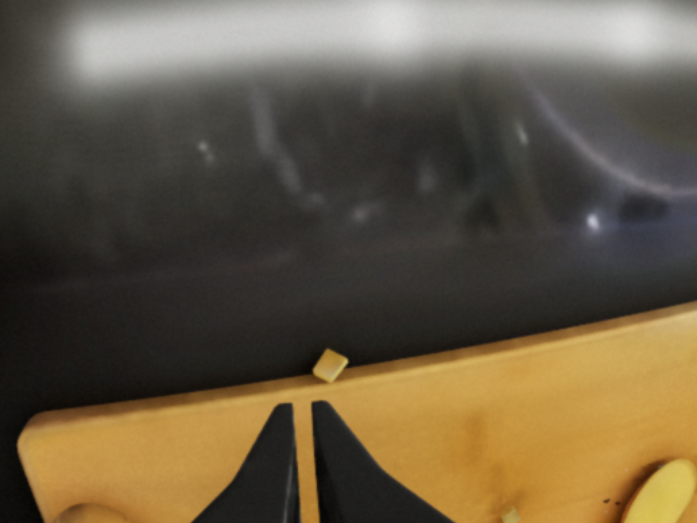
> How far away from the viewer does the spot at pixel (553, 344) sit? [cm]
I'd estimate 19.8 cm.
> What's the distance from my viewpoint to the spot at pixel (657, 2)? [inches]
Around 7.4 in.
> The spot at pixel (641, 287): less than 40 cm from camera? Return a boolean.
true
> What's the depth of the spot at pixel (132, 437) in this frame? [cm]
It's roughly 17.9 cm from the lens.
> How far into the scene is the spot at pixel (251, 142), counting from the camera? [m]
Looks like 0.176 m.
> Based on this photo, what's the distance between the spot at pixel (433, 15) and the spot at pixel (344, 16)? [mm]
Close to 27 mm.
